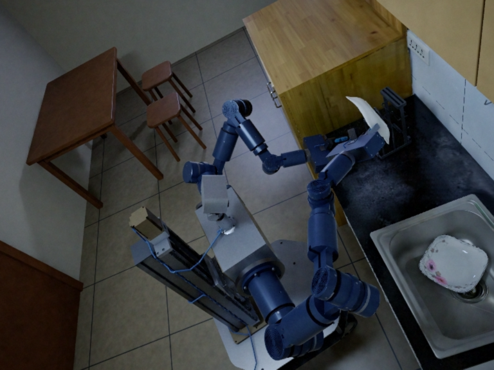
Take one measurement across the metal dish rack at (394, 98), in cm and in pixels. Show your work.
Real size ≈ 25.1 cm
Opposite edges: (390, 88), (394, 152)
Size in pixels = √((394 − 390)² + (152 − 88)²) = 64 px
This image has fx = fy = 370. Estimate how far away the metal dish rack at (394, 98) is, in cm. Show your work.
Distance = focal length × real size ÷ size in pixels = 370 × 25.1 ÷ 64 = 145.1 cm
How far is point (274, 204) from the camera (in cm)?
255.3
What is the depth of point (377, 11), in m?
1.509
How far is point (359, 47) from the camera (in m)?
1.423
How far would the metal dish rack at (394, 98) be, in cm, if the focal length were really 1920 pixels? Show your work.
Distance = focal length × real size ÷ size in pixels = 1920 × 25.1 ÷ 64 = 753.0 cm
